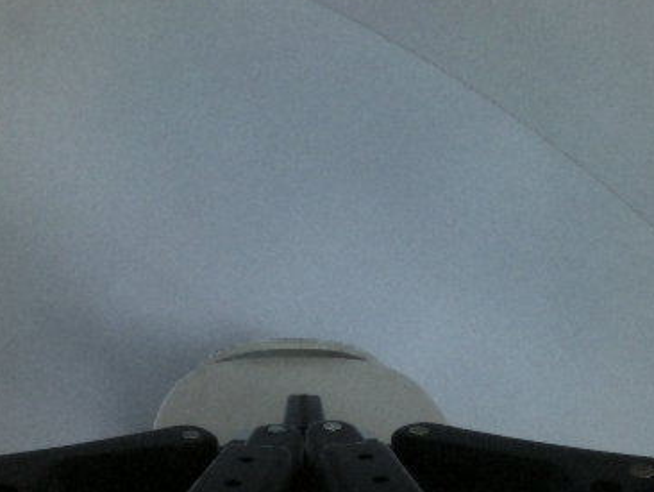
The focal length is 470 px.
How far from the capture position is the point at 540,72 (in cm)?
45.9

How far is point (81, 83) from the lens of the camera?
15.13 inches

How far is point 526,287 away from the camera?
403 millimetres

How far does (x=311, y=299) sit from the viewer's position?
0.375 metres

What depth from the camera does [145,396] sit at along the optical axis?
0.341 meters

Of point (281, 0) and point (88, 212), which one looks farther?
point (281, 0)

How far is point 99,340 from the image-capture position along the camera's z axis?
34.4cm

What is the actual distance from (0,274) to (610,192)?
23.46 inches

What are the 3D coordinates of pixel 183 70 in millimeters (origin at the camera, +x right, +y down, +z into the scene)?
(-130, -162, 400)

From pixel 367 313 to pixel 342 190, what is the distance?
10.5 cm

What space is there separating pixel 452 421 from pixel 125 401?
0.269m

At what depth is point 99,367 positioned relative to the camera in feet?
1.114

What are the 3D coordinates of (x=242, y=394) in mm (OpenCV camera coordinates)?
(-35, 61, 185)

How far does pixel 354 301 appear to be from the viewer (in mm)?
379

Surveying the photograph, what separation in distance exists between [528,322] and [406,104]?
22.7 cm

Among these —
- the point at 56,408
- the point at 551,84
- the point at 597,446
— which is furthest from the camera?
the point at 551,84

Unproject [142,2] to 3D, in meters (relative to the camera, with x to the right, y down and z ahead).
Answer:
(-0.183, -0.248, 0.410)

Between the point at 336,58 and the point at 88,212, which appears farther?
the point at 336,58

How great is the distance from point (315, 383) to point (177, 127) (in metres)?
0.278

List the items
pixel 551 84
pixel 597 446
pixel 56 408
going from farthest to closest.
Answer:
1. pixel 551 84
2. pixel 597 446
3. pixel 56 408

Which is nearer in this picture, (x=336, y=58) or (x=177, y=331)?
(x=177, y=331)

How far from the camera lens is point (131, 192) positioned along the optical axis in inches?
14.61

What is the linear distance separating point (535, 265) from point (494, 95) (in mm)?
173
